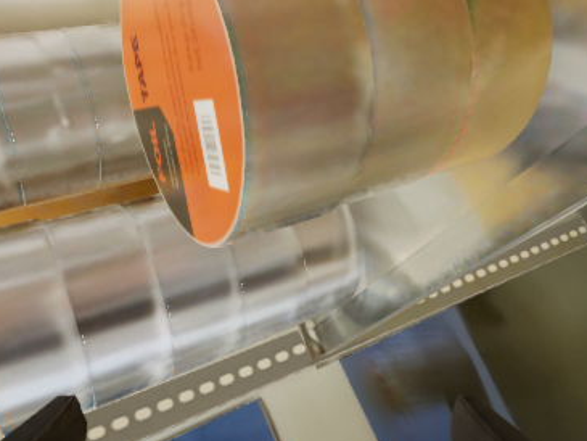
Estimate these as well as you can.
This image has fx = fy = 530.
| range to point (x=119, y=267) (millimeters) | 314 |
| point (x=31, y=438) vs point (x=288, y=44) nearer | point (x=31, y=438) |
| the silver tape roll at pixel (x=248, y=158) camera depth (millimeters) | 167 |
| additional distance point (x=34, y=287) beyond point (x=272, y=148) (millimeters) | 119 |
